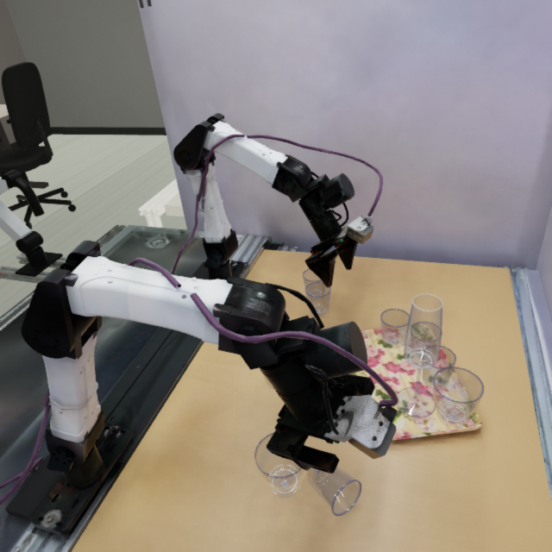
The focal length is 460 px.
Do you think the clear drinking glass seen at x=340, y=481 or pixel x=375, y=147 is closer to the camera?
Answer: clear drinking glass seen at x=340, y=481
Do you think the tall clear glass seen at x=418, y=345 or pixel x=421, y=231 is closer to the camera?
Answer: tall clear glass seen at x=418, y=345
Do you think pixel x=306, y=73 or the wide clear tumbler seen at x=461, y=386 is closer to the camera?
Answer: wide clear tumbler seen at x=461, y=386
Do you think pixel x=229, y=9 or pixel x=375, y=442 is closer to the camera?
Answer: pixel x=375, y=442
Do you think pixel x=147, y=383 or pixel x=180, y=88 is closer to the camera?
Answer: pixel x=147, y=383
